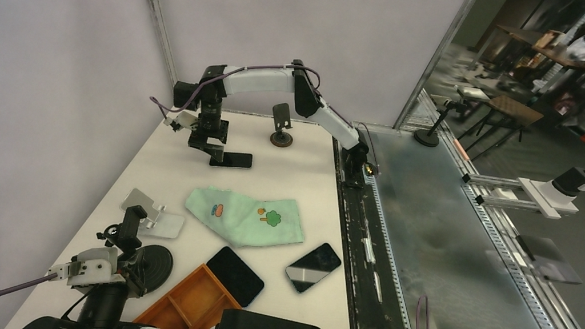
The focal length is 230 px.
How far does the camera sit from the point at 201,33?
2.818 feet

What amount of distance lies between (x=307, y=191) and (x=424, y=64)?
678mm

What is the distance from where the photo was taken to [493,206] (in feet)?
2.71

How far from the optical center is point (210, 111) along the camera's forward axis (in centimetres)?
63.7

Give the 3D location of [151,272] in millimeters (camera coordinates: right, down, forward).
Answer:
(-326, 250, 530)

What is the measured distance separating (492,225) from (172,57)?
1.32 meters

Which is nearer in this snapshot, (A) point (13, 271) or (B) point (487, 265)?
(A) point (13, 271)

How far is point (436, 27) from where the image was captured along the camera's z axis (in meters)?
0.80

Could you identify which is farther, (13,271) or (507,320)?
(507,320)

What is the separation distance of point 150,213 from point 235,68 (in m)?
0.43

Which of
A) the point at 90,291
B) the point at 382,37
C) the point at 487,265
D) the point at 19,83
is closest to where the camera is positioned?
the point at 90,291

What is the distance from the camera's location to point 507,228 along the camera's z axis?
0.78 metres

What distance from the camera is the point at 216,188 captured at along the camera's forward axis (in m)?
0.71

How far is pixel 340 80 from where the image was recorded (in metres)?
0.96

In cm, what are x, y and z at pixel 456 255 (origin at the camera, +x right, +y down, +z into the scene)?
(49.0, 27.1, 68.7)

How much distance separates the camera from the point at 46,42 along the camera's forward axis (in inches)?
19.02

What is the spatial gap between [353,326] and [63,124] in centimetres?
83.6
